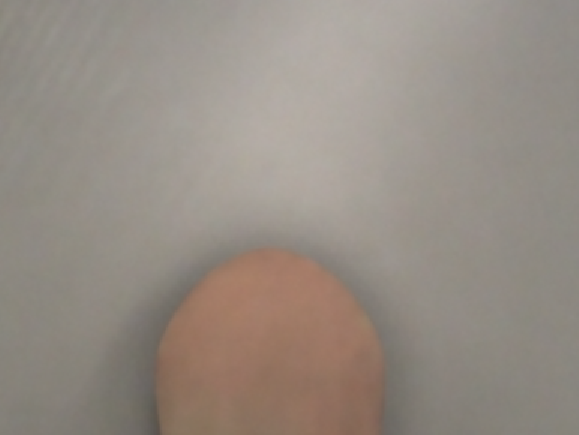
<question>Guess how far the beige makeup sponge at column 290, row 339 is from the lens.</question>
<answer>Approximately 15.1 cm.</answer>
<question>Can you measure the spot at column 122, row 189 to the beige makeup sponge at column 290, row 339?</question>
<answer>About 4.9 cm apart.</answer>
<question>Compute the norm of the vector from the spot at column 81, row 281 to the spot at column 149, row 348.</question>
<answer>~1.6 cm</answer>
